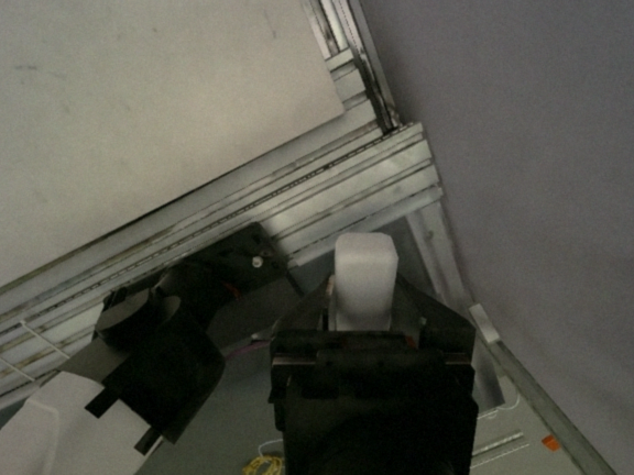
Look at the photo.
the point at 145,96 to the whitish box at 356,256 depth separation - 10 centimetres.
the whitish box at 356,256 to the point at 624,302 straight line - 14 centimetres.
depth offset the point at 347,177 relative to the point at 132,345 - 12 centimetres.
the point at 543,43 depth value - 10 centimetres.
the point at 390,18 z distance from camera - 23 centimetres.
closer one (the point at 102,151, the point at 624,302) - The point at 624,302.
